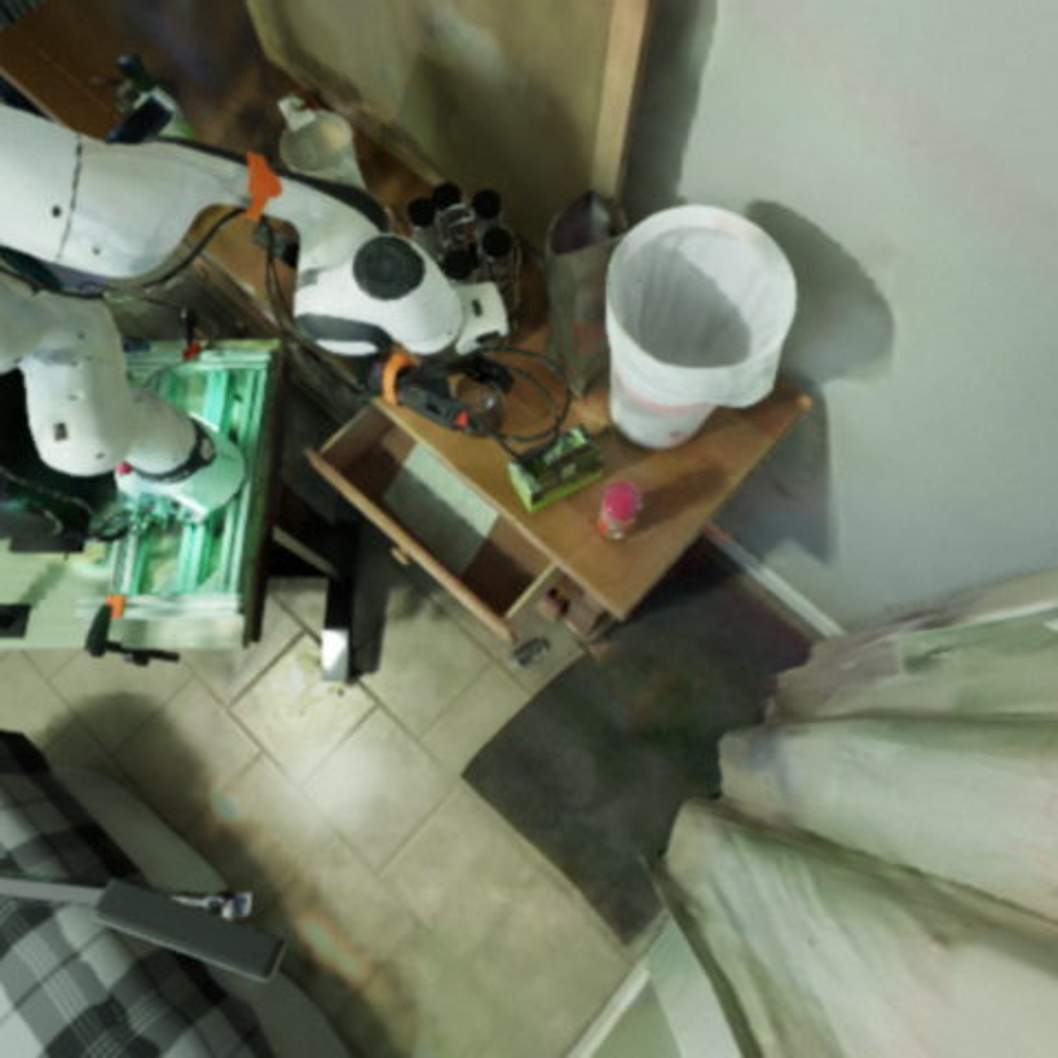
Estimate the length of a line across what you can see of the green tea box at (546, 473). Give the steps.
Real size ~ 14.3 cm
Opposite edges: (517, 489), (597, 446)
Apparent size = sqrt((597 - 517)**2 + (489 - 446)**2) = 91 px
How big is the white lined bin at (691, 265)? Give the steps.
Real size ~ 30.7 cm
Opposite edges: (700, 205), (700, 425)
Apparent size = 425 - 205 = 220 px
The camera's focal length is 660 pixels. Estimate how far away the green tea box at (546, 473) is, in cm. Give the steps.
Distance = focal length * real size / apparent size = 660 * 14.3 / 91 = 103.7 cm
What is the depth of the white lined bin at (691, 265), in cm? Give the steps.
Distance = focal length * real size / apparent size = 660 * 30.7 / 220 = 92.1 cm
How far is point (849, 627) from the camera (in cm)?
176.5
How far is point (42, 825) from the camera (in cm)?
128.3
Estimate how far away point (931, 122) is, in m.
0.703
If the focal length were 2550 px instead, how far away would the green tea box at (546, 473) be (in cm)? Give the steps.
Distance = focal length * real size / apparent size = 2550 * 14.3 / 91 = 400.7 cm
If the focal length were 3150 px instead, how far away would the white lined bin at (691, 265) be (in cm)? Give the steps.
Distance = focal length * real size / apparent size = 3150 * 30.7 / 220 = 439.6 cm
